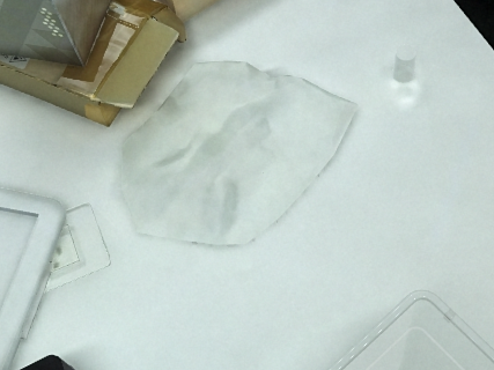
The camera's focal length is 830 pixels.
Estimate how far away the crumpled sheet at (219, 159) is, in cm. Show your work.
Actual size ≈ 22.6 cm
Edge pixels: (152, 234), (295, 76)
Apparent size = √((295 - 152)² + (234 - 76)²) = 213 px
Distance = focal length · actual size / apparent size = 830 · 22.6 / 213 = 88.1 cm
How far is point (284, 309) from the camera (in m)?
0.759
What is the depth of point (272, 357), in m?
0.735
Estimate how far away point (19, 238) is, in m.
0.808
